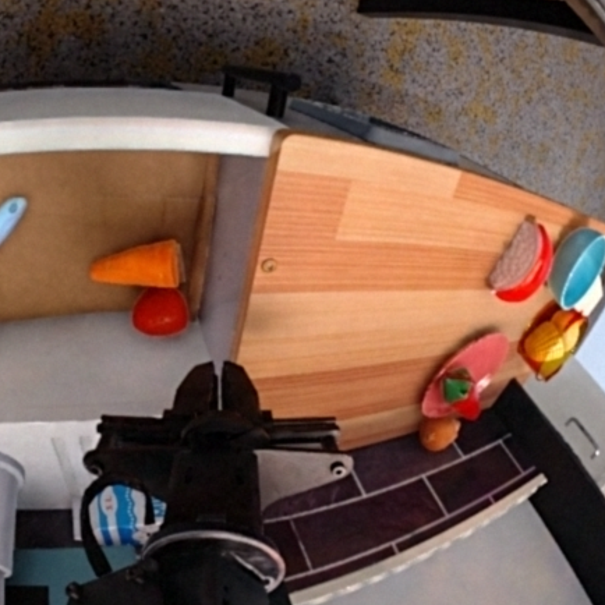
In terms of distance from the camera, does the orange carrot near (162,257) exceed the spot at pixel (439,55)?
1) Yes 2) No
2
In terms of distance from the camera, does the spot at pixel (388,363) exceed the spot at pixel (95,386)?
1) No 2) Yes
2
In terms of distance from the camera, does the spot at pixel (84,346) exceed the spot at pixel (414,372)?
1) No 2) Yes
1
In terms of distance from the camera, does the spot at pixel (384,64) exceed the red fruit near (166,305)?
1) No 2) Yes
2
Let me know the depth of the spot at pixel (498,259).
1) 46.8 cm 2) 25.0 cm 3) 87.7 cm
2
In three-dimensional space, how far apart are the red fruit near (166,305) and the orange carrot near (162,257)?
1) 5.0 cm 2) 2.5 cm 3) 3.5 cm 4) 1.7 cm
3
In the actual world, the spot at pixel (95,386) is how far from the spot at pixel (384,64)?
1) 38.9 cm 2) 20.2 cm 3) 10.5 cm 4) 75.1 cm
4
